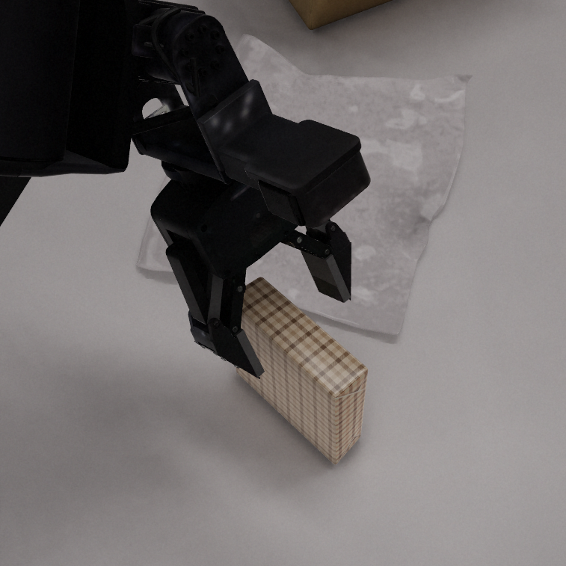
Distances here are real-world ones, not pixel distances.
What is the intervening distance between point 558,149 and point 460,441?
0.28m

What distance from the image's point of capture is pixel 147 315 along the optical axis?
0.90 m

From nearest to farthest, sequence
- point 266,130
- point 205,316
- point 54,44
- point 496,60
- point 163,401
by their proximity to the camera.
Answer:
point 54,44 < point 266,130 < point 205,316 < point 163,401 < point 496,60

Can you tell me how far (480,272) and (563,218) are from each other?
0.284ft

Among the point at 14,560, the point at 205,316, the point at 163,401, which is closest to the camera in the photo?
the point at 205,316

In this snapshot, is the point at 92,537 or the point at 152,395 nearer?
the point at 92,537

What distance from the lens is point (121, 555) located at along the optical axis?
2.623 ft

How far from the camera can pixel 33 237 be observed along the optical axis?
936 mm

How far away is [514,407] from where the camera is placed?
0.86m

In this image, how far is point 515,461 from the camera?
2.737ft

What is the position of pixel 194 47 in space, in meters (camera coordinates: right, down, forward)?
(-0.046, -0.122, 0.615)

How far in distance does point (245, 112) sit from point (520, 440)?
1.132 ft

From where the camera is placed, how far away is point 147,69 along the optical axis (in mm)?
633

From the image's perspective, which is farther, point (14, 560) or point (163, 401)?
point (163, 401)

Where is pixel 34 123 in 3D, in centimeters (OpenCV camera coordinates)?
(-12.3, -7.9, 58.9)

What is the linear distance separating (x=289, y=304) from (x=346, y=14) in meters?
0.37

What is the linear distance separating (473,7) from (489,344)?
0.34m

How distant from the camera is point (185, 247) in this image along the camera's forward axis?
2.280ft

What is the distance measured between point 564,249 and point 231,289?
0.33 meters

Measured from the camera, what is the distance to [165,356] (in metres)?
0.88

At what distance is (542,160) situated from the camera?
38.33 inches

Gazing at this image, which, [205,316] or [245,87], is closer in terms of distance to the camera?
[245,87]

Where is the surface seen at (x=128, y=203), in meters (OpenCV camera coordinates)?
(-0.124, -0.064, 0.952)
